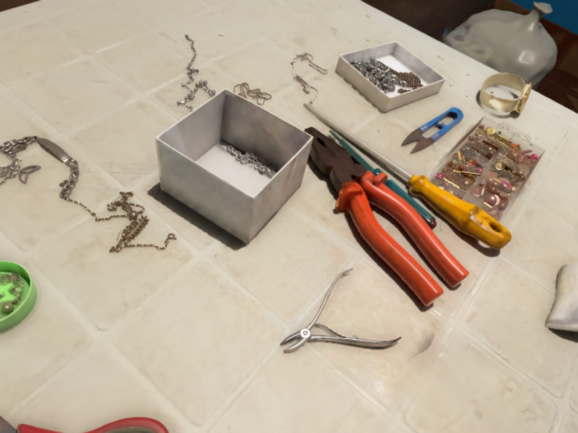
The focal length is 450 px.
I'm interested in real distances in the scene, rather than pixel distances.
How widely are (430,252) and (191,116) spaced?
22.9cm

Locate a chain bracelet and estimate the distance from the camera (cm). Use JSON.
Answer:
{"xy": [52, 147], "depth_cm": 38.8}

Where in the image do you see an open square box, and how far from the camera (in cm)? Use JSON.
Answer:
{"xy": [234, 207], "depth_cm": 34.1}

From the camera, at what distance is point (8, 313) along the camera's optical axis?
0.975 ft

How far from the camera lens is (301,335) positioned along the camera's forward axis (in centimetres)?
32.2

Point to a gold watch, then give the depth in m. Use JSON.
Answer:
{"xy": [503, 78], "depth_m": 0.571}

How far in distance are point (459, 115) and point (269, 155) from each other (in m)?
0.243

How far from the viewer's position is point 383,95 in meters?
0.493

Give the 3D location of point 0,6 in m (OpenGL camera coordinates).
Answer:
(-0.331, 0.241, -0.512)

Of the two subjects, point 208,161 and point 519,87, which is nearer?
point 208,161

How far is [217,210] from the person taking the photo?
0.358 m

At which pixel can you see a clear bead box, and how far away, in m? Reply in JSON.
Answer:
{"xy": [480, 193], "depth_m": 0.437}

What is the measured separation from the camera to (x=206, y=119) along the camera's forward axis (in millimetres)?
388

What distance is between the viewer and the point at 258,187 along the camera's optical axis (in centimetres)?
40.4

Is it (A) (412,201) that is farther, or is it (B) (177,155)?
(A) (412,201)

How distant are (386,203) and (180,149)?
187mm

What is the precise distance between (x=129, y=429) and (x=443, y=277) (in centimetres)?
26.2

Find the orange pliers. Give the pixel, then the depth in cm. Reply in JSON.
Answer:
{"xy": [327, 155], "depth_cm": 42.1}

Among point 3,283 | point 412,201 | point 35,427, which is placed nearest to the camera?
point 35,427

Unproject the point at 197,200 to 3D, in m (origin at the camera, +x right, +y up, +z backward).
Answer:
(-0.075, 0.013, -0.364)

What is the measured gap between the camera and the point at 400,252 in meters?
0.360

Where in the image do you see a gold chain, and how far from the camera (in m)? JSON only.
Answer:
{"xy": [131, 214], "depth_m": 0.359}

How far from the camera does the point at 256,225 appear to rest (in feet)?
1.177
